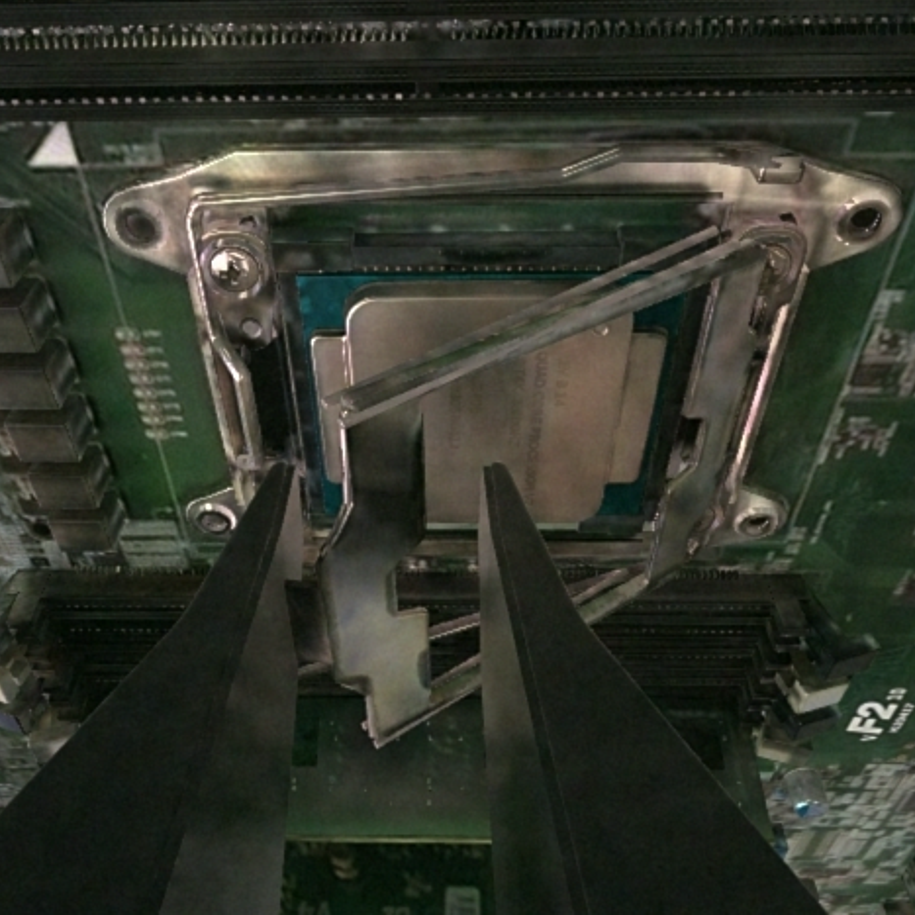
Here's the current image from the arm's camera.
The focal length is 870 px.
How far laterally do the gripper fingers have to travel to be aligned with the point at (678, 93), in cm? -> right 3.2 cm
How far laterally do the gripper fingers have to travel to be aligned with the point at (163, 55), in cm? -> left 2.5 cm
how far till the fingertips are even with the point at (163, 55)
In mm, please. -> around 17 mm
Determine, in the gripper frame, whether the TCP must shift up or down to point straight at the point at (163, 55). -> up
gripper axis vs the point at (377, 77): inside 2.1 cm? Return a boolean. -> false
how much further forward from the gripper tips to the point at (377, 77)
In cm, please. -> around 1.4 cm
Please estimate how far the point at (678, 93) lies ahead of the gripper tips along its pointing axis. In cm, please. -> around 1.3 cm
